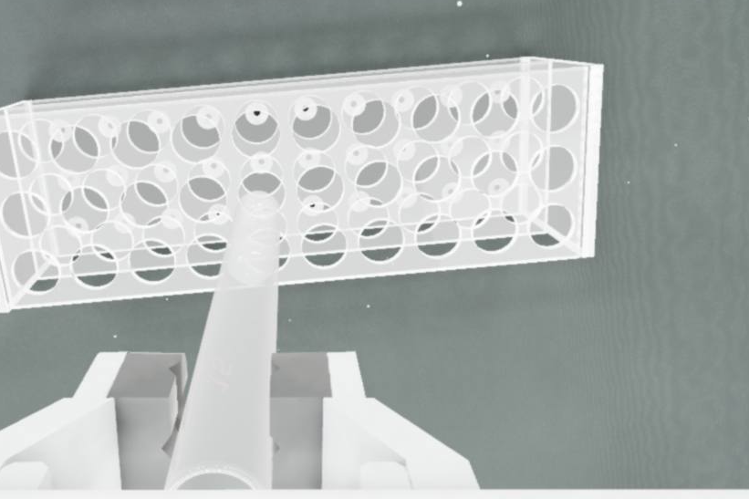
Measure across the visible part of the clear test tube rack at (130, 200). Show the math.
Actual size ~ 9.0 cm
Opposite edges: (278, 78), (298, 283)
Size in the image = sqrt((298 - 278)**2 + (283 - 78)**2) = 206 px
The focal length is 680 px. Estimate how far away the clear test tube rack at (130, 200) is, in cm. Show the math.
Depth = focal length * actual size / size in the image = 680 * 9.0 / 206 = 29.7 cm
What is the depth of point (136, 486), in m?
0.11
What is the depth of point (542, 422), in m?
0.39
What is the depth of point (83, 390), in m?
0.10
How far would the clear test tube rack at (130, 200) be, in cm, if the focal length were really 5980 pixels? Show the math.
Depth = focal length * actual size / size in the image = 5980 * 9.0 / 206 = 261.3 cm
